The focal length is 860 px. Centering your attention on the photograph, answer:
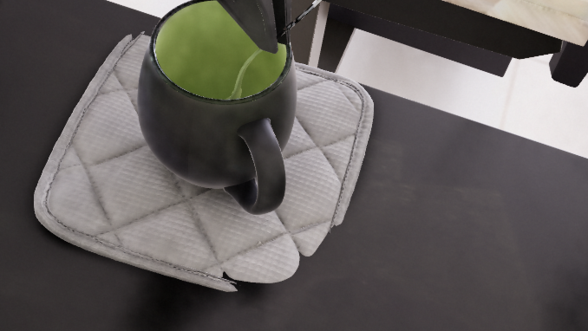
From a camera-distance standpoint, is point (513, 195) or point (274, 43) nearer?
point (274, 43)

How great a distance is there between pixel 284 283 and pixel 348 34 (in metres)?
1.040

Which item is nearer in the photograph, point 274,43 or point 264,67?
point 274,43

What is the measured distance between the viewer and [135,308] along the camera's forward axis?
55.2cm

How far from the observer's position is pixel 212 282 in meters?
0.566

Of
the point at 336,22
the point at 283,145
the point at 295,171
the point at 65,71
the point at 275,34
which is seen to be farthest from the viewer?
the point at 336,22

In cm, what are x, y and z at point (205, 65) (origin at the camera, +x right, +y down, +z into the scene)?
(-6.3, -7.1, 61.2)

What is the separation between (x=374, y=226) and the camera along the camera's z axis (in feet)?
1.987

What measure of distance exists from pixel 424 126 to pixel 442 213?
0.078 meters

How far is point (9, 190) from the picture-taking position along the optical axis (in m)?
0.591

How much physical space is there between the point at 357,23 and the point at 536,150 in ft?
3.079

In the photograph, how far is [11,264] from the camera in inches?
22.03

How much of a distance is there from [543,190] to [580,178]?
0.034m

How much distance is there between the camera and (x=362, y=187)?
0.623m

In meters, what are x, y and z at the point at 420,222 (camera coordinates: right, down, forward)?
(0.090, 0.041, 0.612)

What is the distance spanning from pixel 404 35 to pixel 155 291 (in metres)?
1.075

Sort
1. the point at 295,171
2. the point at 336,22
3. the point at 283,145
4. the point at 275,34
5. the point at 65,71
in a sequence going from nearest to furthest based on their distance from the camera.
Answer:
the point at 275,34, the point at 283,145, the point at 295,171, the point at 65,71, the point at 336,22

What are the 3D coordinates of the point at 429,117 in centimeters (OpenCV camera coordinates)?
(10.6, -3.7, 66.7)

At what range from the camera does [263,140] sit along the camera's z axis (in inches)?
20.26

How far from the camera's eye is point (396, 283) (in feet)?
1.910

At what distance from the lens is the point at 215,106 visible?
0.506 m

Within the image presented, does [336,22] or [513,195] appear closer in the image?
[513,195]

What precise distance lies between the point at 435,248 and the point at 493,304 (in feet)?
0.181
